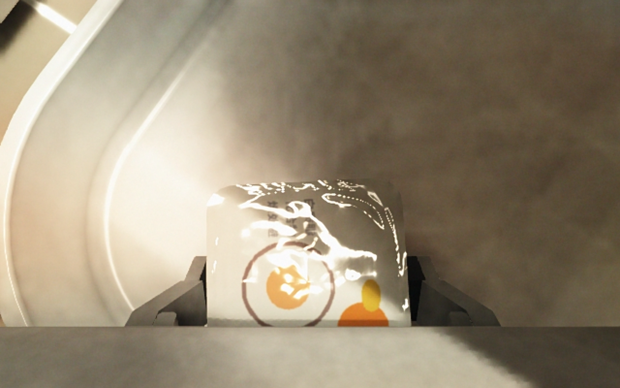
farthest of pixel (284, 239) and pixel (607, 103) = pixel (607, 103)
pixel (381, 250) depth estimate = 139 mm
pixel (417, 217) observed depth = 200 mm
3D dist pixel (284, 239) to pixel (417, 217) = 83 mm
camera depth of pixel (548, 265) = 197 mm
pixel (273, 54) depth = 212 mm
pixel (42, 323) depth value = 152 mm
